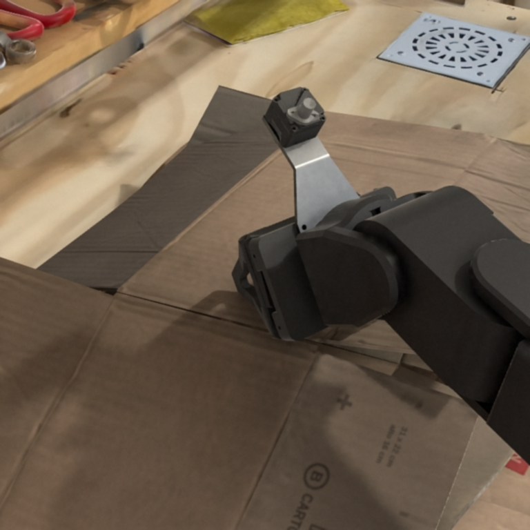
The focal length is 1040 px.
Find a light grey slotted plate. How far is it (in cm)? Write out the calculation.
Pixel: (501, 50)
Opposite edges: (399, 36), (513, 63)
Span in pixels = sqrt((513 - 399)^2 + (63 - 36)^2) = 117 px
True span ≈ 14.9 cm
Depth = focal length * true span / span in pixels = 1040 * 14.9 / 117 = 132.4 cm
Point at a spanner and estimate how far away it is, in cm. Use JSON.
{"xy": [16, 57], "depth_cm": 67.1}
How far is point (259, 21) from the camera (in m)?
1.338
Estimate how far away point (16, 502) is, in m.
0.658
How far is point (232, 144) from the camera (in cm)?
92.7
